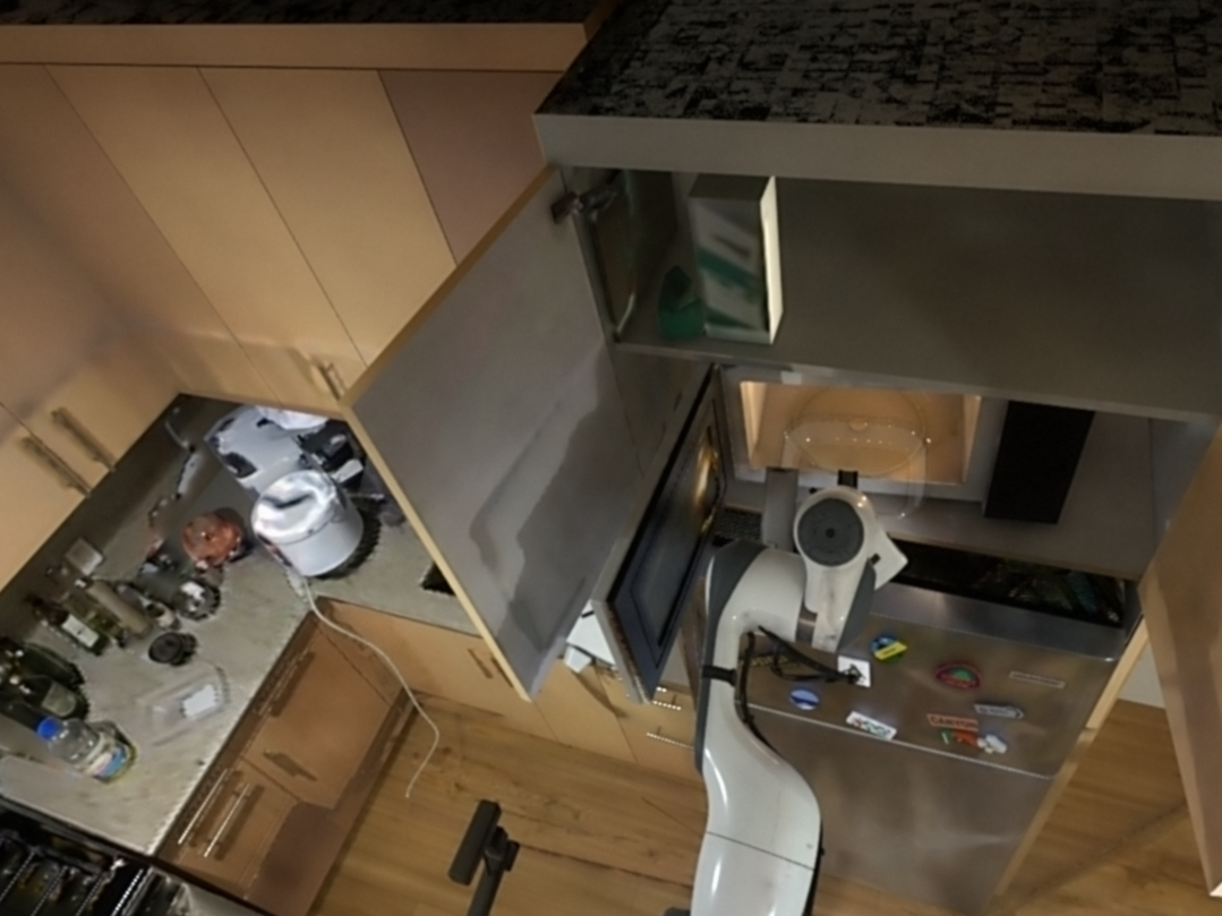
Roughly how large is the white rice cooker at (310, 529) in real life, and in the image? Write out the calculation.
True span ~ 29.6 cm
Opposite edges: (277, 480), (336, 566)
Span in the image = sqrt((336 - 277)**2 + (566 - 480)**2) = 104 px
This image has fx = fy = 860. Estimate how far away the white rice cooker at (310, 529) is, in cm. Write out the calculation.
Distance = focal length * true span / span in the image = 860 * 29.6 / 104 = 244.8 cm
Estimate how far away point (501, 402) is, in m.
1.02
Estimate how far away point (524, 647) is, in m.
1.21
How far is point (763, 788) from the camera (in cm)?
83.1
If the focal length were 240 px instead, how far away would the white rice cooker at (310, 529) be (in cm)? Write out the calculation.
Distance = focal length * true span / span in the image = 240 * 29.6 / 104 = 68.3 cm
